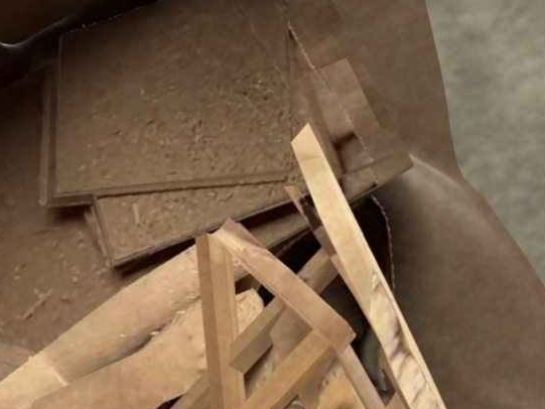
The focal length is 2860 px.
The direct distance between the surface at (307, 160) and the brown board near (196, 68) works out to 49 cm.
The long wood plank near (309, 156) has a depth from the camera of 237 cm.
In camera coordinates, the brown board near (196, 68) has a depth of 284 cm.
The camera sees the surface at (50, 54) at a depth of 288 cm.
The surface at (136, 28) and the surface at (376, 43) sit about 26 cm from each other.
The range from the camera to the surface at (376, 43) is 293 cm.
Of the surface at (437, 311) and the surface at (307, 160), the one farther from the camera is the surface at (437, 311).
The z-distance from the camera to the surface at (136, 28) is 285 cm.
